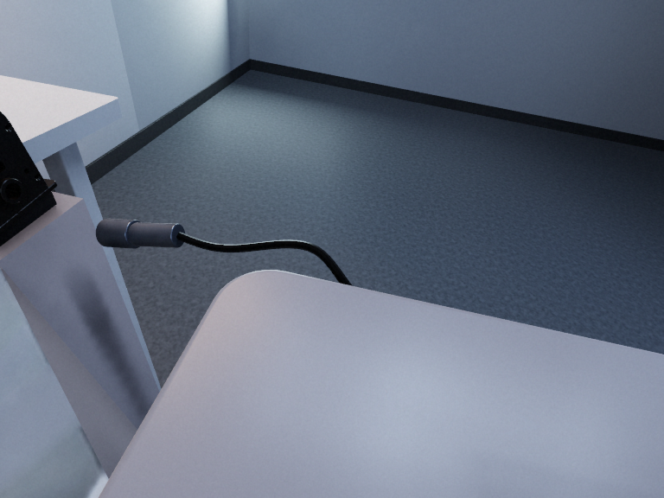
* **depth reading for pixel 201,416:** 14.0 cm
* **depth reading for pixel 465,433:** 14.8 cm
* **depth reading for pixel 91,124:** 44.4 cm
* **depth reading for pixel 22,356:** 23.4 cm
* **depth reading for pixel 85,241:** 31.0 cm
